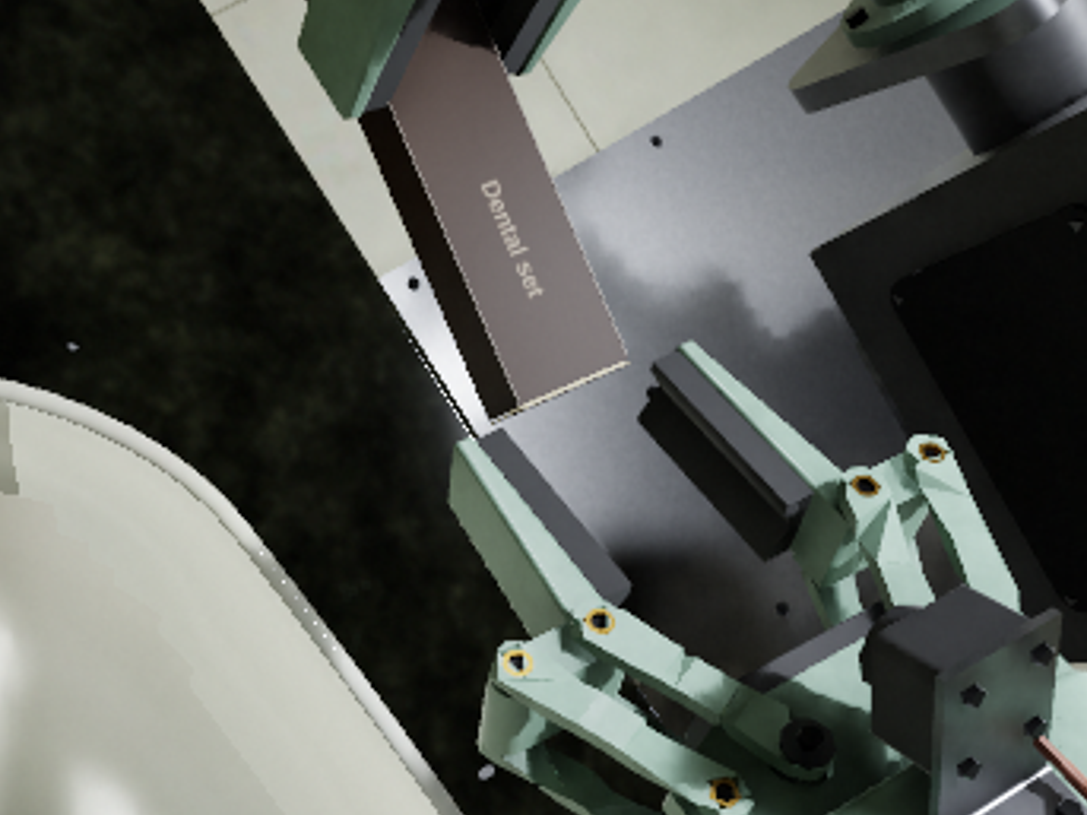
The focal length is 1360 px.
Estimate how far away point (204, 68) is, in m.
0.496
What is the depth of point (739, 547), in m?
1.003
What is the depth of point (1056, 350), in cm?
64.0
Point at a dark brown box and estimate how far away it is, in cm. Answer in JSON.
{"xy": [467, 201], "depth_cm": 31.0}
